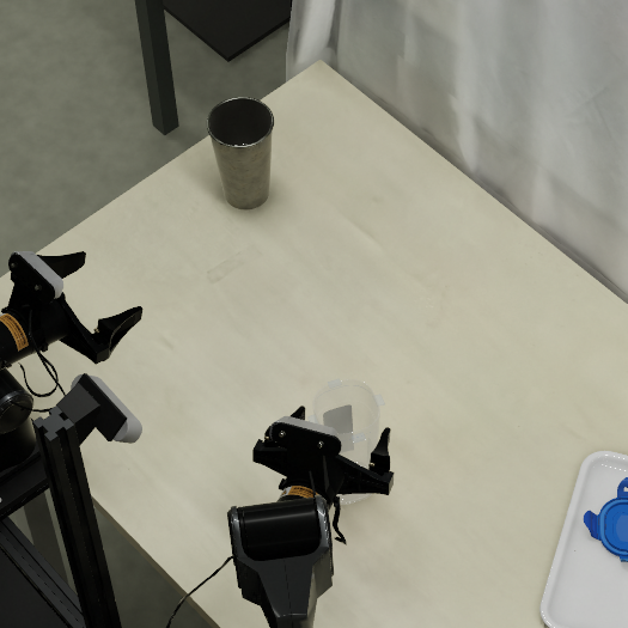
The true width of the metal cup at (238, 119) is 8 cm.
Along its longest axis, the metal cup at (238, 119) measures 16 cm.
